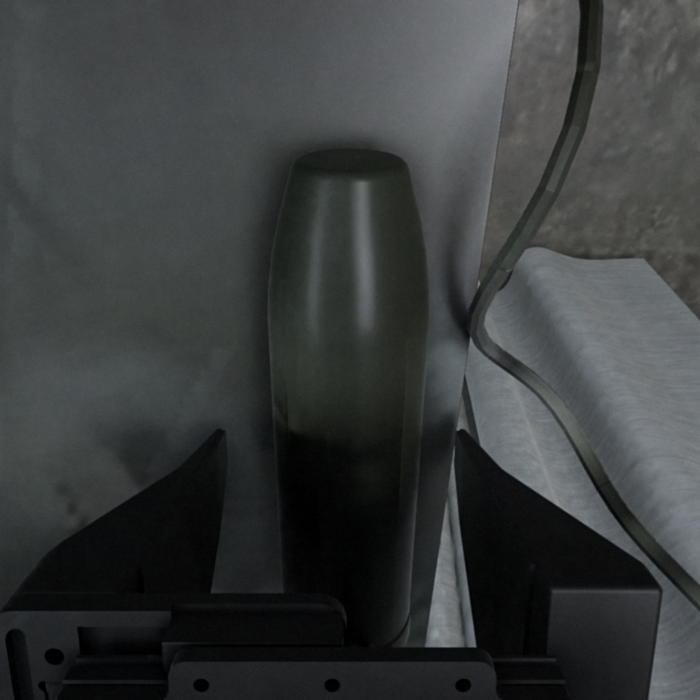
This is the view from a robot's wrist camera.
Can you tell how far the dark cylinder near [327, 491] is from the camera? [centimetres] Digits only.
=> 16.1
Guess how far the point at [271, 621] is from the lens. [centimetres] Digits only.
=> 11.1
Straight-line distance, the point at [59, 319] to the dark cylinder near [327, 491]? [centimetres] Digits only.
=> 8.9
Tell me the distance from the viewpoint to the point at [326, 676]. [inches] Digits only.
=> 4.0
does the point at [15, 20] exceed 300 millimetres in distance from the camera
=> no
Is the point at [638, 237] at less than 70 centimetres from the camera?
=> no
